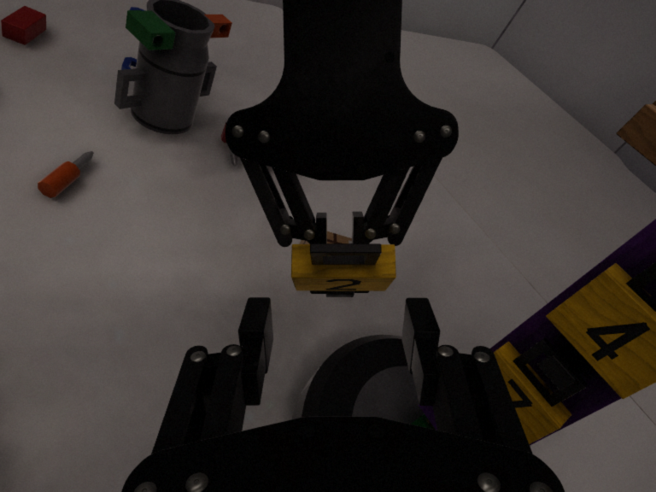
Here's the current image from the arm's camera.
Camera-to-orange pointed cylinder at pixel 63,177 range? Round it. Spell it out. Thirty-two centimetres
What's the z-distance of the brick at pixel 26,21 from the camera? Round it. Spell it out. Forty-one centimetres
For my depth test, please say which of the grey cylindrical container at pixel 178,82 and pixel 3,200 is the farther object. The grey cylindrical container at pixel 178,82
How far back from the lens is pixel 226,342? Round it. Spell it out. Thirty centimetres
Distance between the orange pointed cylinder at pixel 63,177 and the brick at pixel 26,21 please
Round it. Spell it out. Twenty centimetres
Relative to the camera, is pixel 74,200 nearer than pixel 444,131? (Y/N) N
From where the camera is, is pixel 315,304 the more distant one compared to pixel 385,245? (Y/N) Y
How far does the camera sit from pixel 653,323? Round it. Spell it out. Fourteen centimetres
